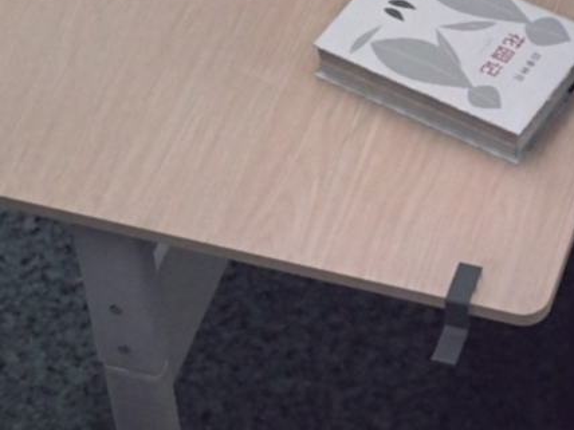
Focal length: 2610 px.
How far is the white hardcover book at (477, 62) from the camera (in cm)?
236.9
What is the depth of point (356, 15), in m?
2.347
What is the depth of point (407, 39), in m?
2.326
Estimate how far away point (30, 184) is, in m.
2.278
